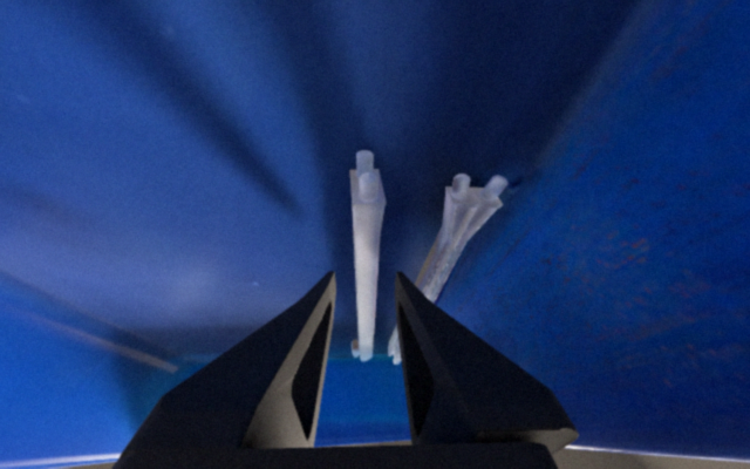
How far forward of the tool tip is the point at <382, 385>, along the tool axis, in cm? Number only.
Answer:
5.4
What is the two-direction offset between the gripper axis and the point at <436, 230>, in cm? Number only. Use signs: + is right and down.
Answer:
[3.8, -2.4]
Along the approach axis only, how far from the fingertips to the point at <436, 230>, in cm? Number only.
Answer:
1.1
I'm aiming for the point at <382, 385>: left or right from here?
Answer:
right
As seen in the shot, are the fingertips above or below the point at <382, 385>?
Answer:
above
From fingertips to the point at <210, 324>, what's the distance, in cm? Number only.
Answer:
16.6
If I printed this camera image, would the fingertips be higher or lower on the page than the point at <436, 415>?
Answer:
higher
